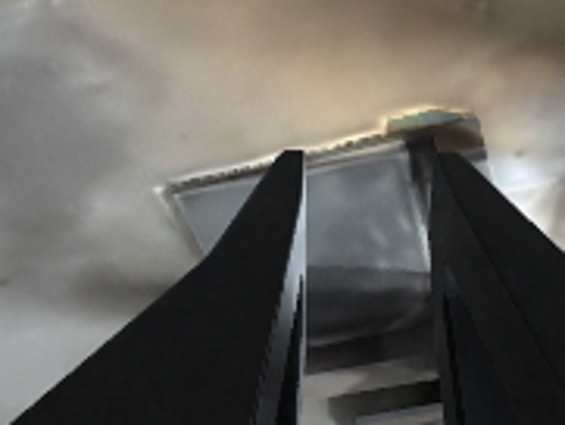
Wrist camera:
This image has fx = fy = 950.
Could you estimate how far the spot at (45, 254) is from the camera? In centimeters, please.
Approx. 37.3 cm.
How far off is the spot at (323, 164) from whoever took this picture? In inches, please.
Approx. 13.1 in.
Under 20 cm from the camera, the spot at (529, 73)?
No.
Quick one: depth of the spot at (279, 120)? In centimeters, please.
Approx. 32.7 cm.
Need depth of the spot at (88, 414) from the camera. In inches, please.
Approx. 2.5 in.
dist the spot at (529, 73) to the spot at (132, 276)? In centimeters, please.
Approx. 17.2 cm.
